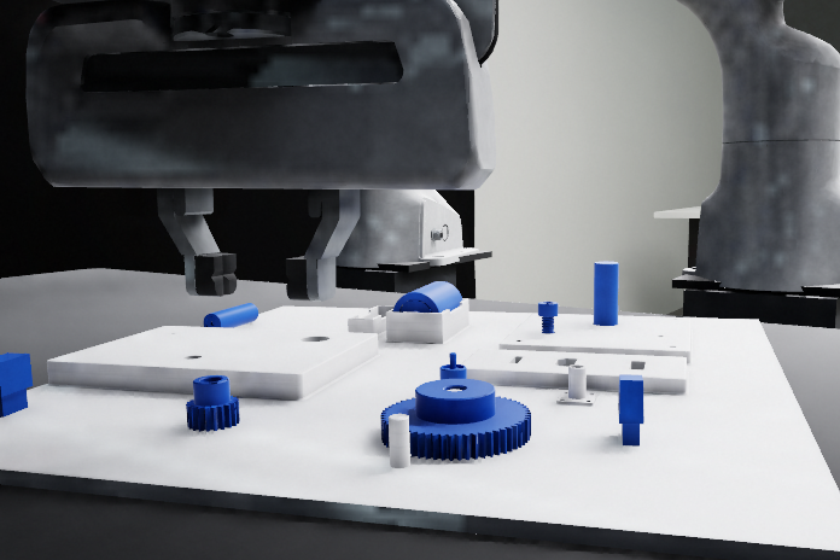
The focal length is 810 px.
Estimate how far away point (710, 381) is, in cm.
41.9
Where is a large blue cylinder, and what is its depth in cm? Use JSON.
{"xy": [449, 299], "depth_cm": 55.4}
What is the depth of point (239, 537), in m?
0.261
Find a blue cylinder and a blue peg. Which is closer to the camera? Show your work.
Blue cylinder: pixel (238, 314), depth ~ 59.2 cm
Blue peg: pixel (601, 270), depth ~ 53.0 cm
Depths: 53.0 < 59.2
Closer: blue peg
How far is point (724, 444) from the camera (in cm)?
32.2
